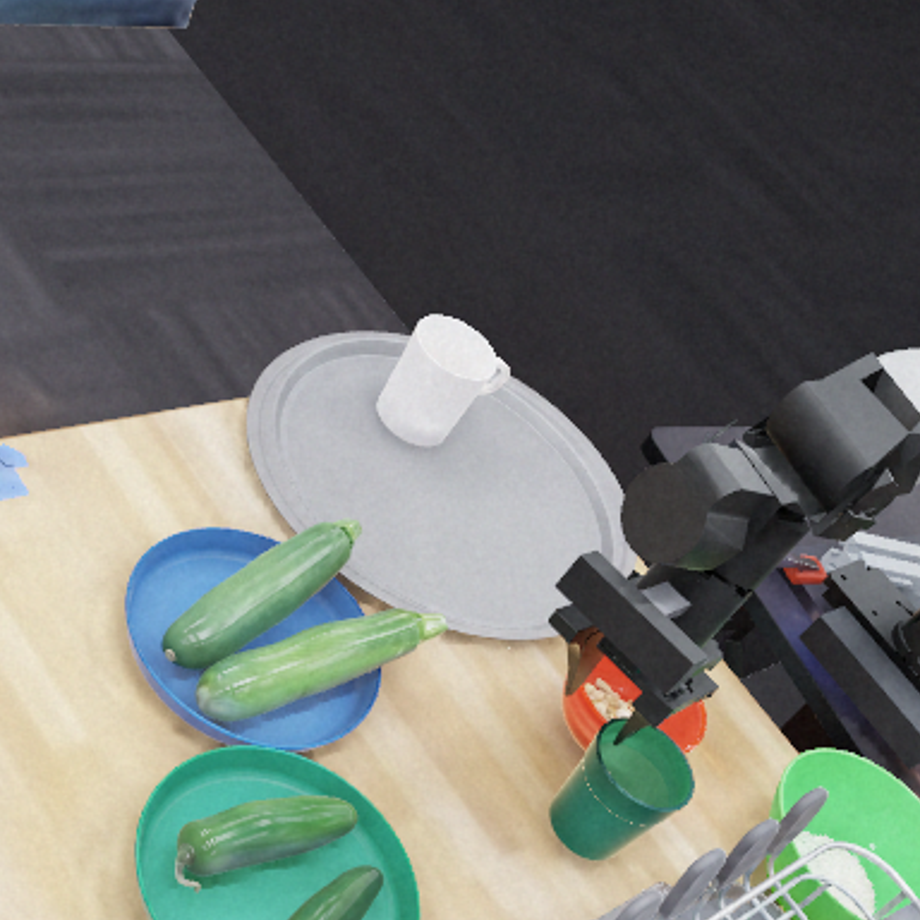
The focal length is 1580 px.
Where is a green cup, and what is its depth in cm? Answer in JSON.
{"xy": [619, 794], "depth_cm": 103.0}
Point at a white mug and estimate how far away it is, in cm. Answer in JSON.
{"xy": [418, 415], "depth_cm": 127.6}
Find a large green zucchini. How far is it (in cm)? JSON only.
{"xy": [391, 631], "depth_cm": 107.4}
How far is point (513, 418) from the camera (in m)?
1.389
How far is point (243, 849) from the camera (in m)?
0.931
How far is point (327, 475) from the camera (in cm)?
123.0
